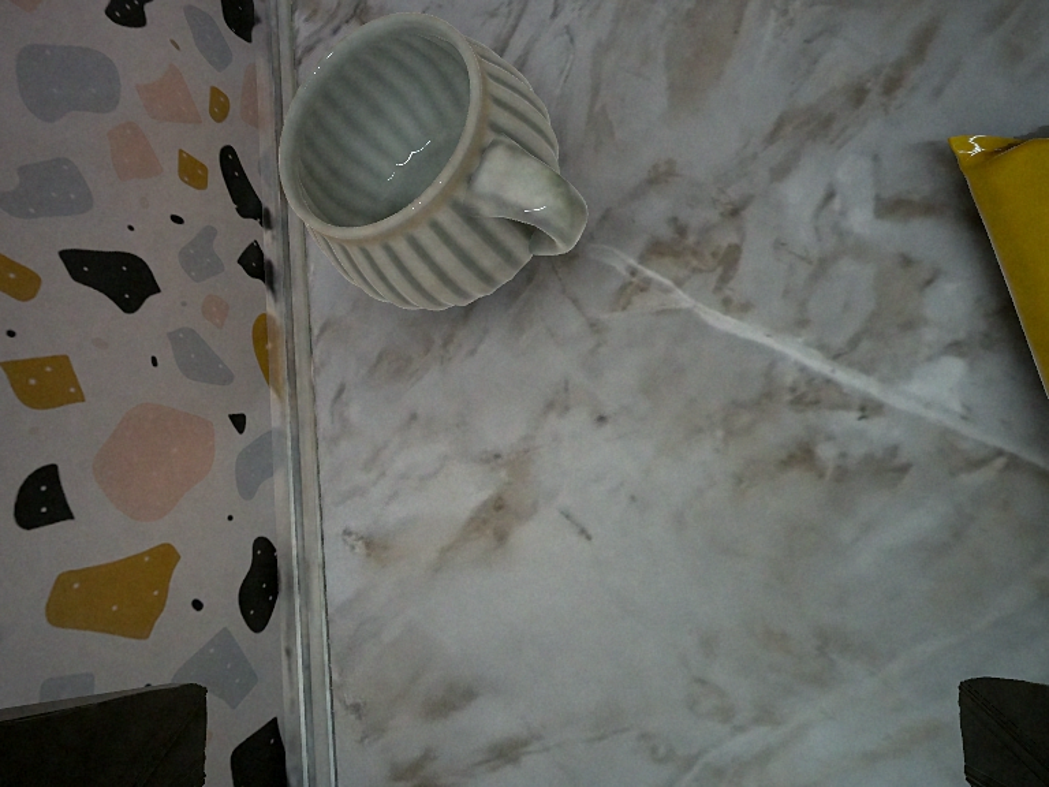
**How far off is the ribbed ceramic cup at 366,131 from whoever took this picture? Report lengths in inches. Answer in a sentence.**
The ribbed ceramic cup at 366,131 appears at a camera distance of 9.9 inches.

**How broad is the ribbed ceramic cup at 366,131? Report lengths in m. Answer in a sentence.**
The width of the ribbed ceramic cup at 366,131 is 0.097 meters.

